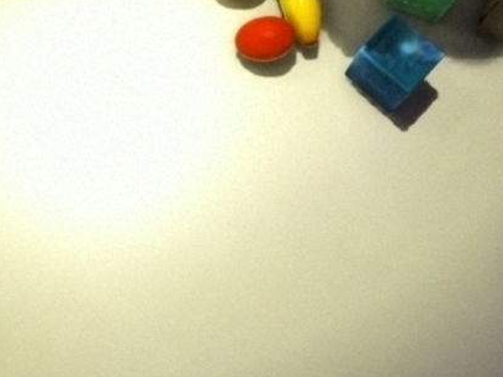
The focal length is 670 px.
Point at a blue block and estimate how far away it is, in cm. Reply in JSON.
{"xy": [388, 74], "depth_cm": 56.2}
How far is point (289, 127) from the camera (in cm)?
59.2
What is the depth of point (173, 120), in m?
0.578
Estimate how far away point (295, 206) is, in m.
0.569
